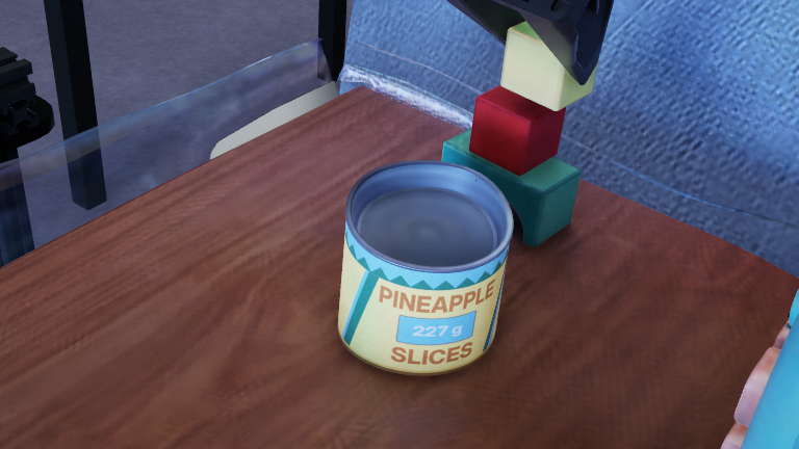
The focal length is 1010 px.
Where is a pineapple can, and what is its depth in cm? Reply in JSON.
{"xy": [439, 281], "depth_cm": 36.2}
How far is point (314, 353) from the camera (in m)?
0.40
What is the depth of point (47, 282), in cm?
42.1
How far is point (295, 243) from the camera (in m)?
0.46
